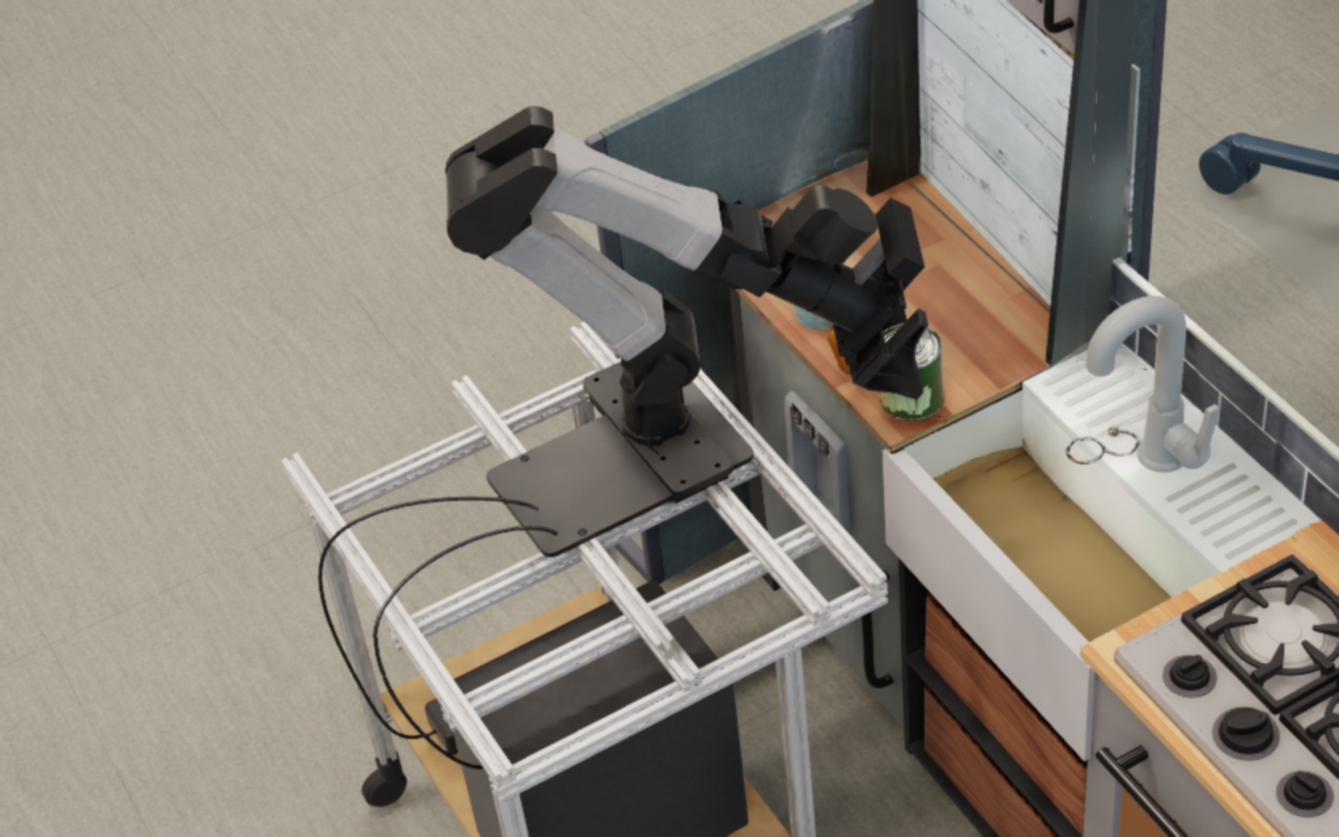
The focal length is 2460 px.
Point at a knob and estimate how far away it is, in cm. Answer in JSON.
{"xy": [1236, 726], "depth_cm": 216.8}
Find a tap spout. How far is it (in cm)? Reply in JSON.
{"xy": [1173, 327], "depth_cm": 231.0}
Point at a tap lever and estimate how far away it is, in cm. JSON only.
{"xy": [1198, 445], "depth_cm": 236.8}
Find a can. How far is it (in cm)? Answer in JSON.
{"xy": [901, 403], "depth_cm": 248.9}
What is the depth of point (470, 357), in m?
3.419
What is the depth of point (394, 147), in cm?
376.8
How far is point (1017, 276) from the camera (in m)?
2.655
